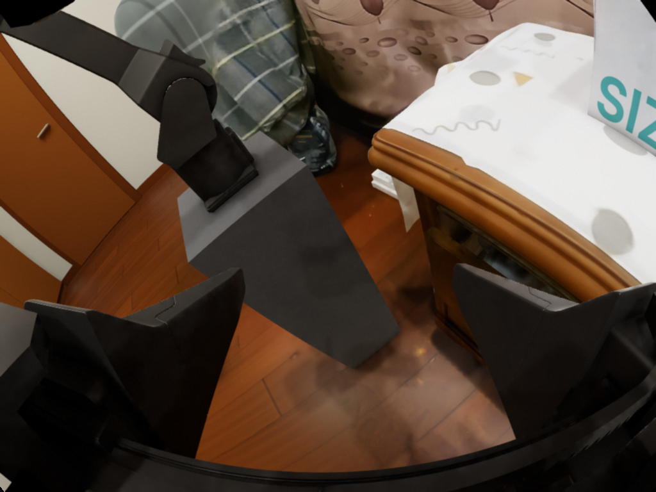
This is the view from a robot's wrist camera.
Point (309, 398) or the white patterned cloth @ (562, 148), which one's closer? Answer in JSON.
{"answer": "white patterned cloth @ (562, 148)"}
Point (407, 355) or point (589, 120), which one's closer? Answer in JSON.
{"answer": "point (589, 120)"}
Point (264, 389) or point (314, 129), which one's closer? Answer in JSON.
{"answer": "point (264, 389)"}
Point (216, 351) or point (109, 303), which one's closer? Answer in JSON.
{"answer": "point (216, 351)"}
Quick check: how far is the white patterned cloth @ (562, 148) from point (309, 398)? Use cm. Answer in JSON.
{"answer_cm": 65}
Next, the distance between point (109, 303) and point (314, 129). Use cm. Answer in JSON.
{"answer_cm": 142}
